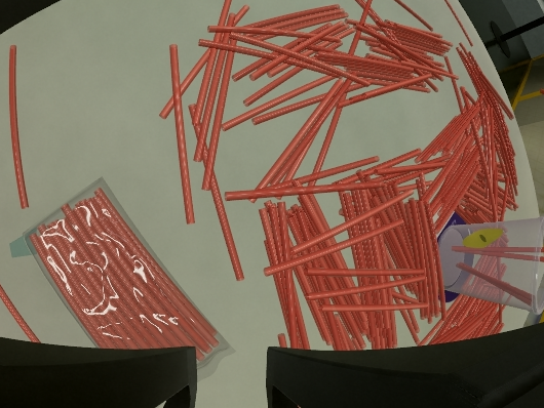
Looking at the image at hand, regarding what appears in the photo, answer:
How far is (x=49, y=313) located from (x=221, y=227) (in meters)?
0.135

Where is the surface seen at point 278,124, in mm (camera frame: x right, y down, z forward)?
(6, -60, 217)

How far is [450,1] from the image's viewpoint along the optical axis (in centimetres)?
38.0

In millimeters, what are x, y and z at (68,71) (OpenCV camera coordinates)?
(-140, -94, 154)

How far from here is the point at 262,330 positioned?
20.5 centimetres

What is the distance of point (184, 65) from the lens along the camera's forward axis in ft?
0.621

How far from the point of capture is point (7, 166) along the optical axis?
136mm

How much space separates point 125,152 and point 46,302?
11.7 cm

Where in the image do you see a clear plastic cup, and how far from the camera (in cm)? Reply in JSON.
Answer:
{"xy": [503, 272], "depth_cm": 20.5}

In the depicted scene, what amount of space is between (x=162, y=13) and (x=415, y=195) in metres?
0.285

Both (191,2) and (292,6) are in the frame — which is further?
(292,6)

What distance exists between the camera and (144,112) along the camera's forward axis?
0.177 metres

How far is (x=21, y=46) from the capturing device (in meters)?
0.137

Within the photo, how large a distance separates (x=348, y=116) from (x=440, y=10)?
1.109 ft

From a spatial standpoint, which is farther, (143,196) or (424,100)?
(424,100)

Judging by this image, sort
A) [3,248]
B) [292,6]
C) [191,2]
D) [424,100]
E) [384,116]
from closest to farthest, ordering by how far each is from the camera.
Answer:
[3,248], [191,2], [292,6], [384,116], [424,100]

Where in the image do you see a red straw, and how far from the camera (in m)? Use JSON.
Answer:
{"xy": [423, 221], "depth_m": 0.230}

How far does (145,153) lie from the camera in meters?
0.177

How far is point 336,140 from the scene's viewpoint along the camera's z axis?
239 millimetres
